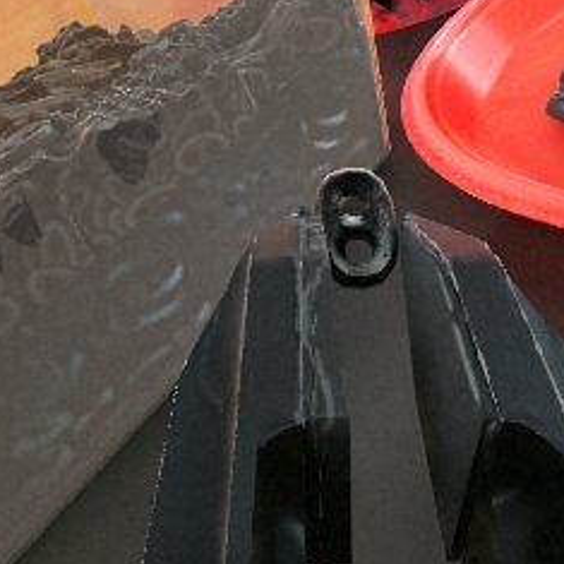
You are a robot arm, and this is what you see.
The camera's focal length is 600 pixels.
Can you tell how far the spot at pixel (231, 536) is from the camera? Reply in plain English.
About 49 mm from the camera.

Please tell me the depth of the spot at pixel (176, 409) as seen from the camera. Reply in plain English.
About 67 mm from the camera.

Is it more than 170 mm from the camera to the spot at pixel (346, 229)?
no

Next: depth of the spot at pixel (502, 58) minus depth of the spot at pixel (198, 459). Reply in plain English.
The gap is 184 mm.

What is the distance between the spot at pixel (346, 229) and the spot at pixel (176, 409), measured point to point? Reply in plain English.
Somewhere around 48 mm.

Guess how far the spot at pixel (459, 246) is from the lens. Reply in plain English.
80 mm.

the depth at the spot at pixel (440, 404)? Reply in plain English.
It's 75 mm away.

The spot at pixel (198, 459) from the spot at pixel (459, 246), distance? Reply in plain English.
My estimate is 44 mm.

